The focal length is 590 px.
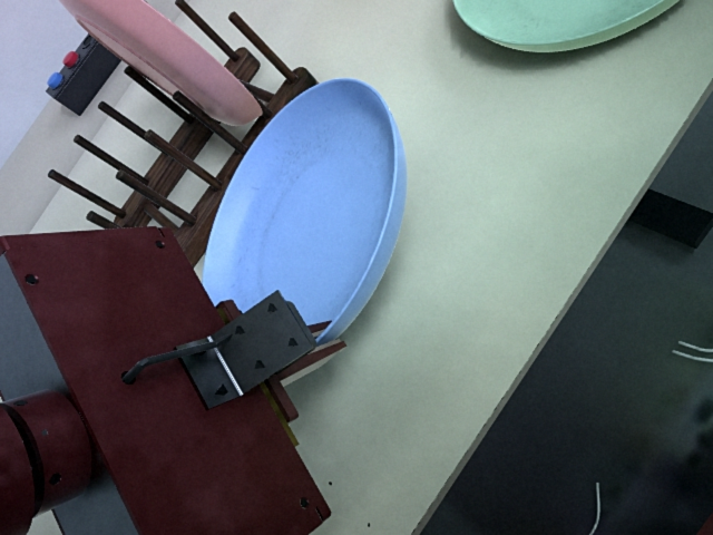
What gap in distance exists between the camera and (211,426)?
0.217 meters

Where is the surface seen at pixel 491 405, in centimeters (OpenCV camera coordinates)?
(7.5, 7.6, 32.9)

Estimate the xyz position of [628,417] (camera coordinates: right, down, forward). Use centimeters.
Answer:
(46.2, 25.4, 100.7)

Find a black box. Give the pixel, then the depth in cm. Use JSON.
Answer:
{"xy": [76, 79], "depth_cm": 75.1}

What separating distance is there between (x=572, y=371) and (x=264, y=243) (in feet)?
2.727

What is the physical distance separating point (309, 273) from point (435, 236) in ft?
0.289

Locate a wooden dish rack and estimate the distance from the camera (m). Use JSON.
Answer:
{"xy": [196, 231], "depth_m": 0.503}

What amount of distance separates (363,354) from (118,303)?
7.70 inches

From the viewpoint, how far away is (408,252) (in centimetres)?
40.2

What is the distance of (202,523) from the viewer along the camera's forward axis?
19.3cm

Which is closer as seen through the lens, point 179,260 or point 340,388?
point 179,260

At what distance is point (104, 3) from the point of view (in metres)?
0.391

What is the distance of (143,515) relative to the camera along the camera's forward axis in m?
0.181

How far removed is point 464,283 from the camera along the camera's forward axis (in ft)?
1.211

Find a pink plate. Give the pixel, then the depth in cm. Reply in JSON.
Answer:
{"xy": [176, 50], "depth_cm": 40.4}

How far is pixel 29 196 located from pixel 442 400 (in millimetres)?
645

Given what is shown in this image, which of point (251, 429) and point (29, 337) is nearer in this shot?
point (29, 337)

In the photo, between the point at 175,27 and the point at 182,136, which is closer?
the point at 175,27

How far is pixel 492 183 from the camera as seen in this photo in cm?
38.8

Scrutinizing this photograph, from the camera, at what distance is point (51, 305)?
202 millimetres
